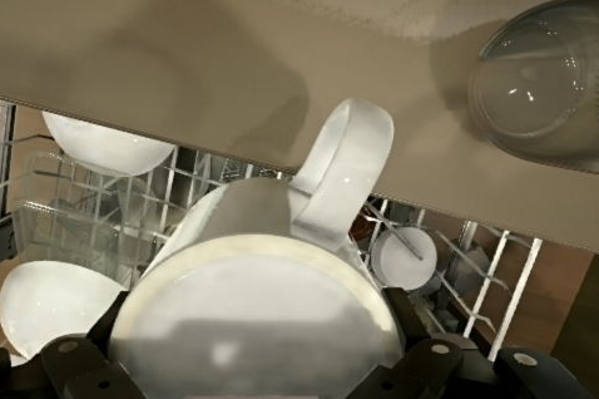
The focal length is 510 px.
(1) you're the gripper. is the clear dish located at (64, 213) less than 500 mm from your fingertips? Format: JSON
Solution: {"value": true}
